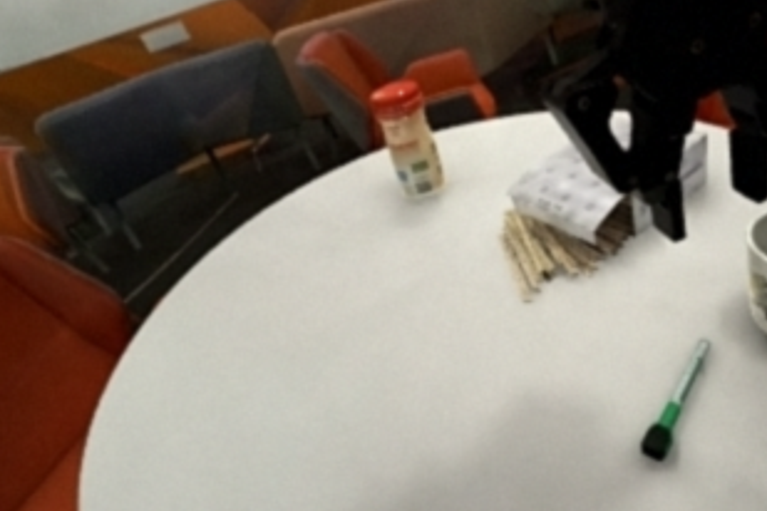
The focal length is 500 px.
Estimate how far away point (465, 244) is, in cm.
66.9
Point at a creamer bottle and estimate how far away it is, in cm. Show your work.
Position in the image: (425, 162)
Endpoints: (403, 119), (428, 198)
Size in the image = sqrt((428 - 403)^2 + (198 - 119)^2) = 83 px
Physical size ≈ 13.3 cm
Distance = focal length * physical size / size in the image = 500 * 13.3 / 83 = 80.1 cm
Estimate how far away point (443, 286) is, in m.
0.609
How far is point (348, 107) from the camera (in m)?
1.748
